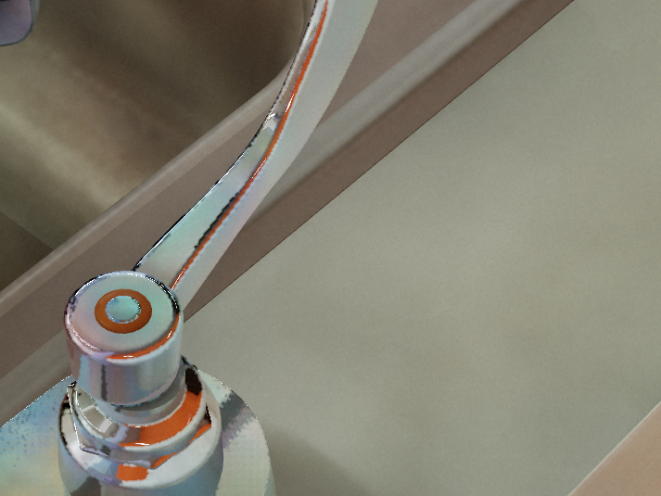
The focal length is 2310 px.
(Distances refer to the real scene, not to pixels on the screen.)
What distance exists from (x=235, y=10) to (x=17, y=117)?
0.101 meters

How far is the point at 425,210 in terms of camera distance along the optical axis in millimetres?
519

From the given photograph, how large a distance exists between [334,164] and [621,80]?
7.5cm

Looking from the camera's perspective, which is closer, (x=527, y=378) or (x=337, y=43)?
(x=337, y=43)

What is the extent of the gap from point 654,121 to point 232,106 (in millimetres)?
140

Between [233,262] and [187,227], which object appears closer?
[187,227]

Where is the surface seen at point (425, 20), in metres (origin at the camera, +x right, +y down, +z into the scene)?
(0.023, -0.055, 0.556)

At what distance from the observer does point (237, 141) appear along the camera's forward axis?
528mm

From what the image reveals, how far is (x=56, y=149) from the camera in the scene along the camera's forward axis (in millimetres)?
674

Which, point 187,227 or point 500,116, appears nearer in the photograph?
point 187,227

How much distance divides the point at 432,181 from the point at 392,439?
73 millimetres

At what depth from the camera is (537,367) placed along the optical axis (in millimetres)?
490

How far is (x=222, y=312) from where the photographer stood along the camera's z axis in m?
0.497

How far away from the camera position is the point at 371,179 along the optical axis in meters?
0.524

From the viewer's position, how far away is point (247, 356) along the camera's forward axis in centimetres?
49.0

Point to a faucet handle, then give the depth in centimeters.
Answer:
(149,296), 41.5 centimeters

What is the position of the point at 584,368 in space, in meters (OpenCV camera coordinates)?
(0.054, 0.026, 0.491)

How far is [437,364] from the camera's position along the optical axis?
1.608ft
